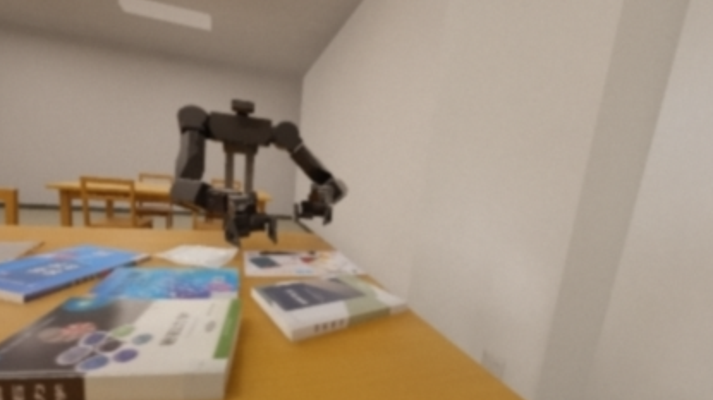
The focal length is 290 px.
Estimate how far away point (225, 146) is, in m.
1.38
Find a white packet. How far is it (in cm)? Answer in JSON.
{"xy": [207, 258], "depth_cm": 79.9}
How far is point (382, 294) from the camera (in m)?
0.62
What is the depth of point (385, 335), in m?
0.49
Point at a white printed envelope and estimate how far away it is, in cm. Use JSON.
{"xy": [299, 268], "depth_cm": 79.5}
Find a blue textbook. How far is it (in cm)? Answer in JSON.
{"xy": [55, 270], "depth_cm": 60.4}
